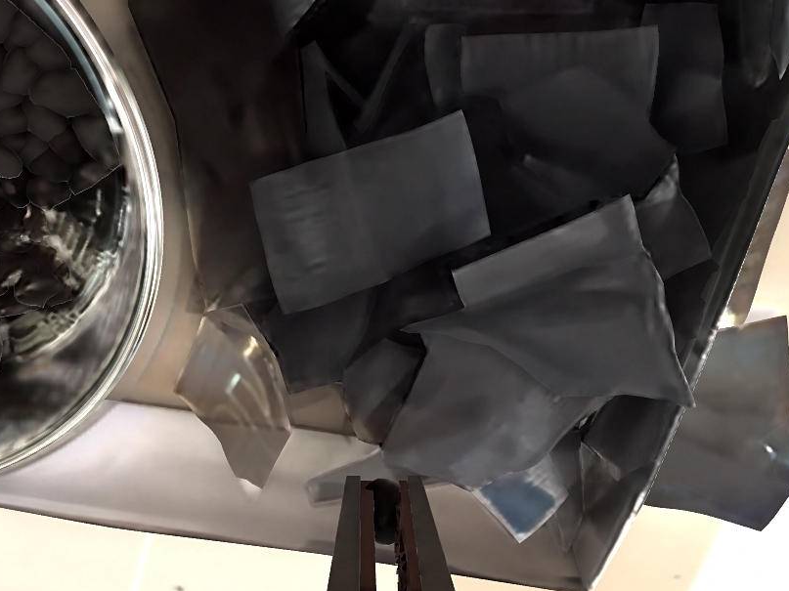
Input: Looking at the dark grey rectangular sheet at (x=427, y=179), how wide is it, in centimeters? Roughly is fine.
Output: about 4 cm
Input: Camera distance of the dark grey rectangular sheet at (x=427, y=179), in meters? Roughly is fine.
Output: about 0.25 m
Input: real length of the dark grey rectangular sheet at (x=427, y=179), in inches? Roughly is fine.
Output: about 3 in
